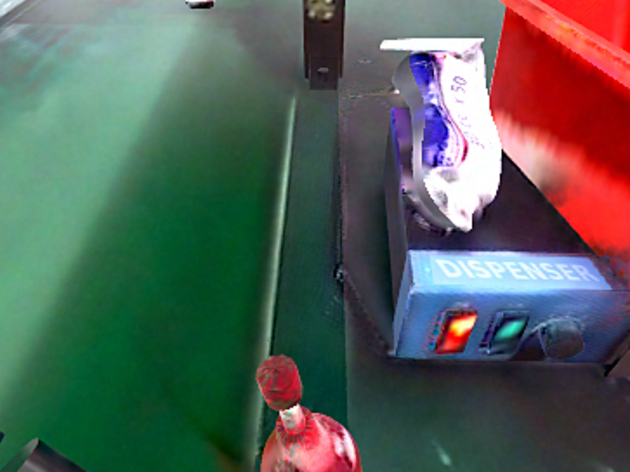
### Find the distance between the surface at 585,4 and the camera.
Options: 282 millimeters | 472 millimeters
282 millimeters

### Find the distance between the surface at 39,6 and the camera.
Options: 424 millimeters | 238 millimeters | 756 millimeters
756 millimeters

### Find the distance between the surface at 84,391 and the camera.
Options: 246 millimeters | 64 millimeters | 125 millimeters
246 millimeters

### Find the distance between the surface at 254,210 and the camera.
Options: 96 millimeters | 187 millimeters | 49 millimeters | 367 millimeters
367 millimeters

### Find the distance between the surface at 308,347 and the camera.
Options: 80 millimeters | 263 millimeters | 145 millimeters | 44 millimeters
263 millimeters

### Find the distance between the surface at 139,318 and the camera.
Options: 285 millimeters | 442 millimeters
285 millimeters

